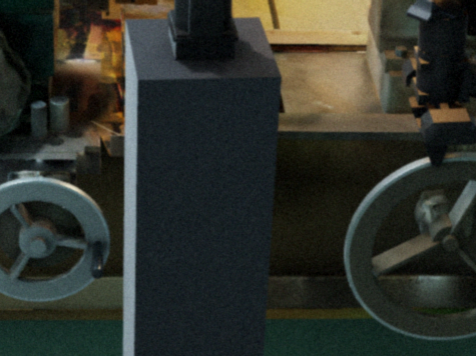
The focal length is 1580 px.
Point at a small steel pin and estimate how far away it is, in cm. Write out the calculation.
Location: (36, 126)
Edges: (39, 101), (39, 137)
Apparent span = 137 - 101 = 36 px
Real span ≈ 4.5 cm
Depth = focal length × real span / apparent span = 1580 × 4.5 / 36 = 197.5 cm
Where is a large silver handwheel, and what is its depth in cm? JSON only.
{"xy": [394, 314], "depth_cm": 204.5}
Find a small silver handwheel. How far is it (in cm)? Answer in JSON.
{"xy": [22, 226], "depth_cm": 186.1}
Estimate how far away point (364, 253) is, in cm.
199.1
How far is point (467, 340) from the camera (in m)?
2.218
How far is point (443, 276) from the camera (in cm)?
210.2
